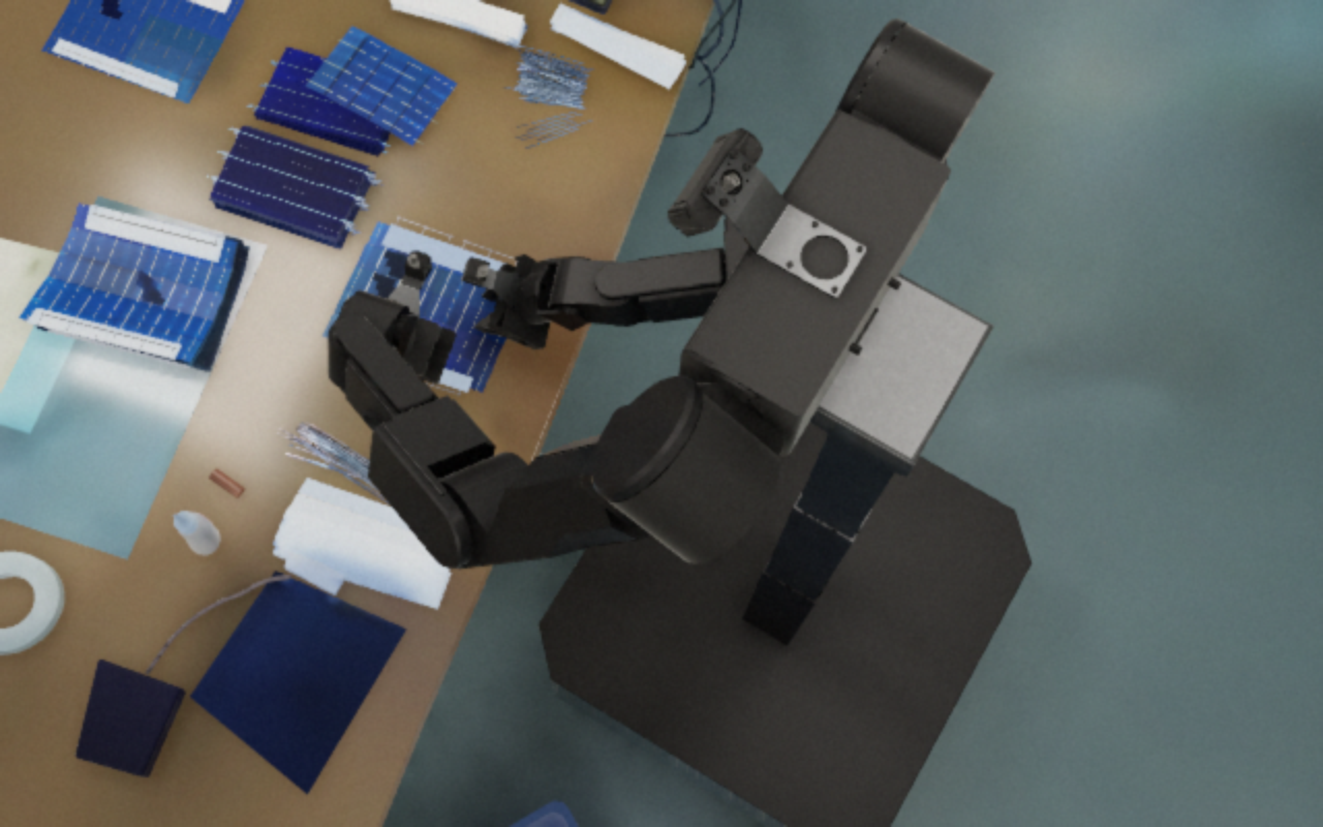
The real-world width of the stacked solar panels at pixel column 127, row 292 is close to 0.2 meters.
